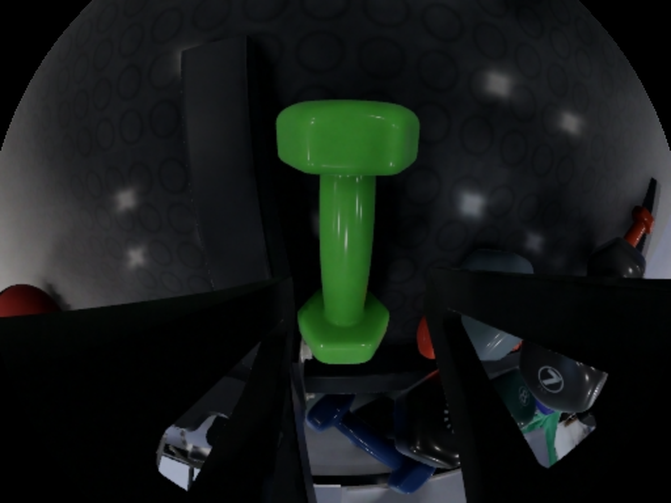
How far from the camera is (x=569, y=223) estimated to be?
6.12 inches

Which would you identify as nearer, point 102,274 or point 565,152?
point 565,152

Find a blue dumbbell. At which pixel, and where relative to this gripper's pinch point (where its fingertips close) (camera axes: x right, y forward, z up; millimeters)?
[413, 470], offset (80, 109, -233)

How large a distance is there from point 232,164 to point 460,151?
5.33 inches

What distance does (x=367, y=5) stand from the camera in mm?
83

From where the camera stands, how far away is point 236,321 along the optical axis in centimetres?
3.1

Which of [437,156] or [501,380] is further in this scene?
[501,380]

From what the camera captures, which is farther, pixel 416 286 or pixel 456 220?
pixel 416 286

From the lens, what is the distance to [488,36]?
84 millimetres

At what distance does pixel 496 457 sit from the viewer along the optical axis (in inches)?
1.13

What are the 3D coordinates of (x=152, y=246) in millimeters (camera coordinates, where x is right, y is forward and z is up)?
(-160, 169, 4)

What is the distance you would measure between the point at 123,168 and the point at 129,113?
44 millimetres

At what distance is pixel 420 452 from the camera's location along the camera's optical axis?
0.419ft

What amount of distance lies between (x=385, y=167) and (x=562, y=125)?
0.17 m

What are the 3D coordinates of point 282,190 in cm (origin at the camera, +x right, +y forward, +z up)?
(-3.4, 14.7, 3.9)

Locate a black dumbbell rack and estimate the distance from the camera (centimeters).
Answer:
(219, 130), 10.2 centimeters

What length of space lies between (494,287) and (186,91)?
0.505ft

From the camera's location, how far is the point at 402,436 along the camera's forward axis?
146 millimetres

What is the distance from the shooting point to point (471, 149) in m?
0.13
